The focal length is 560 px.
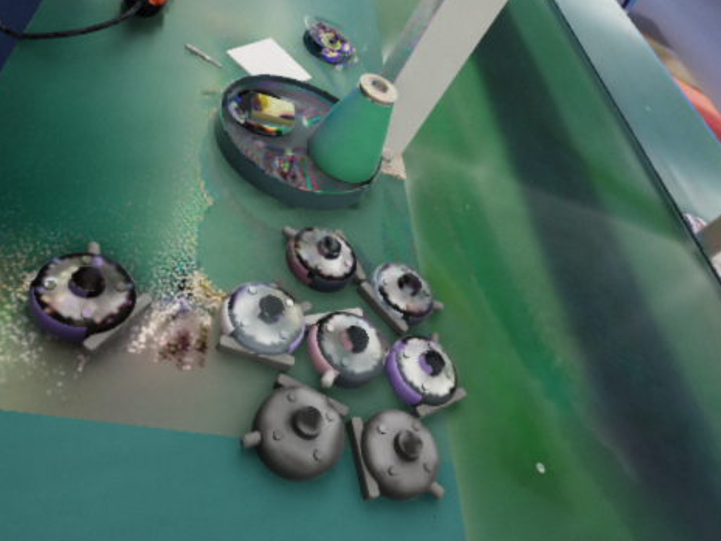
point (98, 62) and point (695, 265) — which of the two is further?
point (695, 265)

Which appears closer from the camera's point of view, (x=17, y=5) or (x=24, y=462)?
(x=24, y=462)

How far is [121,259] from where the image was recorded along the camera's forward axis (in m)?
0.332

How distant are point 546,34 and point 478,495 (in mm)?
876

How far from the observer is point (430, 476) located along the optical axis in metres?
0.323

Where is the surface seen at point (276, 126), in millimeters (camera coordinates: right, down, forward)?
(-66, -114, 444)

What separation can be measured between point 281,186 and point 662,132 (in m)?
0.789

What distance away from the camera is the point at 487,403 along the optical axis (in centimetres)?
39.8

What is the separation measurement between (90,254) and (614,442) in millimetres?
393

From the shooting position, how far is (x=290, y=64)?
0.540 meters

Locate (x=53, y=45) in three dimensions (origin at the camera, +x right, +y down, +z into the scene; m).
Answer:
(-0.227, -0.166, 0.412)

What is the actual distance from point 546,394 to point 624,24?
3.857 feet

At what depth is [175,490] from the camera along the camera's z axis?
271 millimetres

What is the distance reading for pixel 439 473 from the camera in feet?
1.130

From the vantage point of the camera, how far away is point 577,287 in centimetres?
54.1

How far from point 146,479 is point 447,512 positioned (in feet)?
0.561

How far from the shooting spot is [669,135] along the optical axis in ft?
3.094

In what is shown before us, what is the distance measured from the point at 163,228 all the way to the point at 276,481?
0.566 ft

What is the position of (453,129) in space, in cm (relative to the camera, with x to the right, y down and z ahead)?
(10.2, -15.5, 61.8)

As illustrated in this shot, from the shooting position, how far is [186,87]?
0.452 metres

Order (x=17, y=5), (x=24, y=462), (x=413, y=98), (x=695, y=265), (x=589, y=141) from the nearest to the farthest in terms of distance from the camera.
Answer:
(x=24, y=462), (x=413, y=98), (x=695, y=265), (x=589, y=141), (x=17, y=5)

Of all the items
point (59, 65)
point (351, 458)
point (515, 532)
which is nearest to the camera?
point (351, 458)

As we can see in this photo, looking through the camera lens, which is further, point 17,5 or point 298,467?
point 17,5
